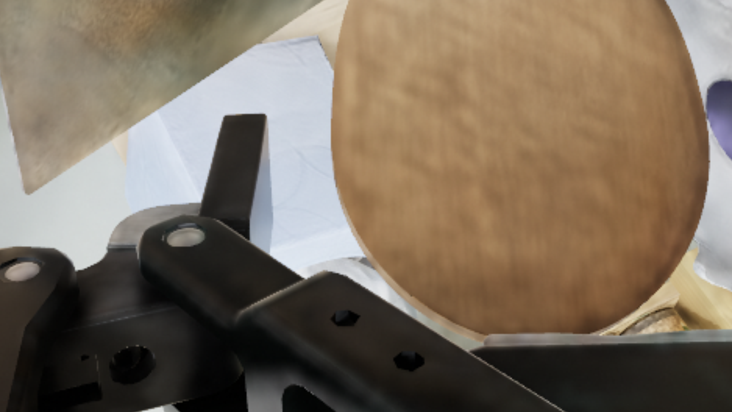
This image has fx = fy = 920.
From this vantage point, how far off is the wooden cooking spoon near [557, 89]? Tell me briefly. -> Around 16.3 cm.
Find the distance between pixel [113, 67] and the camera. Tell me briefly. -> Maybe 17.2 cm.
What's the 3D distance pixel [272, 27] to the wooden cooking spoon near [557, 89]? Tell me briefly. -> They're about 7.8 cm apart.
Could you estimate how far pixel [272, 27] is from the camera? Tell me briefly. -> Around 21.5 cm.
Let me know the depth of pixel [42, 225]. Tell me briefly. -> Approximately 70.6 cm.
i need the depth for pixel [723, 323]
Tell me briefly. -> Pixel [723, 323] sits about 51.9 cm away.
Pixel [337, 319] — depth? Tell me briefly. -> Approximately 9.2 cm.
